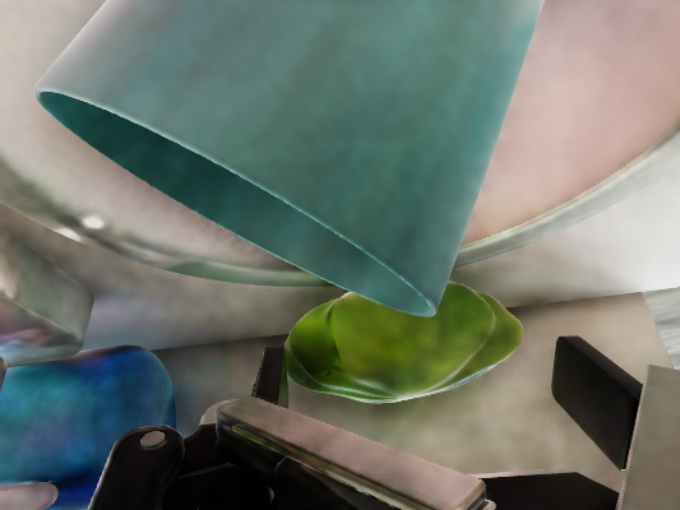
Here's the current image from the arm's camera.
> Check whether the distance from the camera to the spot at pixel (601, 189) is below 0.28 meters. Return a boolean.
True
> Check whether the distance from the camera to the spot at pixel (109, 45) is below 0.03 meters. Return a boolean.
False
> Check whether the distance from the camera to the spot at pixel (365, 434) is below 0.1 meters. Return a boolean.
False
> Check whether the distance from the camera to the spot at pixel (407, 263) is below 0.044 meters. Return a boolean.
False
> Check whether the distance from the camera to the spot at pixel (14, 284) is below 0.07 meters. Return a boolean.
False
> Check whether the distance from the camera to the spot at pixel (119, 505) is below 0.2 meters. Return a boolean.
True
